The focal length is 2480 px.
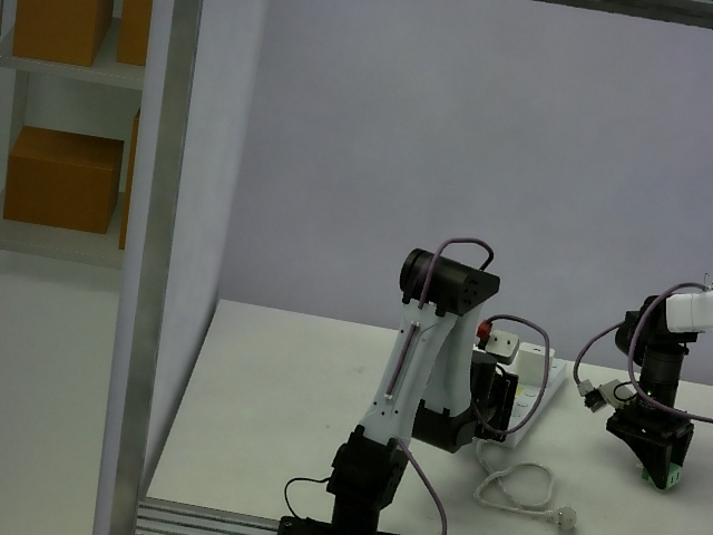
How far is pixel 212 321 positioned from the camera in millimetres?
3971

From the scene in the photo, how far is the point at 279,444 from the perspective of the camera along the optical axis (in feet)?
11.856

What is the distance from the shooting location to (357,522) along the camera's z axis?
129.52 inches

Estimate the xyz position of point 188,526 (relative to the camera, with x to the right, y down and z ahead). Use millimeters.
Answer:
(-227, 351, 3359)

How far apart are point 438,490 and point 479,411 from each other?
0.136 meters

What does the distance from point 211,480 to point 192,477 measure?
2.7cm

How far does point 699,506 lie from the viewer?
11.903ft

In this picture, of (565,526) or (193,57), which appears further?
(565,526)

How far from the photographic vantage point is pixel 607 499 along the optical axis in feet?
11.827

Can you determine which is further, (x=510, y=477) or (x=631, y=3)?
(x=510, y=477)

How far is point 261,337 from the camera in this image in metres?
3.944

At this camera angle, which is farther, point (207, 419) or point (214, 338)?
point (214, 338)

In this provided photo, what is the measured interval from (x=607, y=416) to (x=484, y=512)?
42.4 centimetres

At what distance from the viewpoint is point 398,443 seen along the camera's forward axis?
10.693 feet

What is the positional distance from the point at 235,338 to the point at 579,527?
70.3cm

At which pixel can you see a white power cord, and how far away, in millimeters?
(565, 514), 3494 millimeters

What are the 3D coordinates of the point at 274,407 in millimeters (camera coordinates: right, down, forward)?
(-123, 210, 3722)

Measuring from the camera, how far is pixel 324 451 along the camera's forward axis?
3.612m
